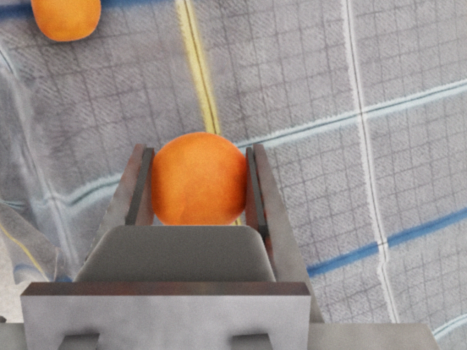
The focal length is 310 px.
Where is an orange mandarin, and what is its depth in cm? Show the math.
Position in the image: (204, 183)
Edges: (151, 178), (246, 178)
Size in pixels = 246 − 151 = 95 px
True size ≈ 3.5 cm
Depth = focal length × true size ÷ size in pixels = 310 × 3.5 ÷ 95 = 11.4 cm
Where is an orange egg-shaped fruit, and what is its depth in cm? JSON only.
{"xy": [67, 0], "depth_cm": 15.1}
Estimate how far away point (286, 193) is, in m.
0.229
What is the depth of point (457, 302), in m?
0.281
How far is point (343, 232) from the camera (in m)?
0.241
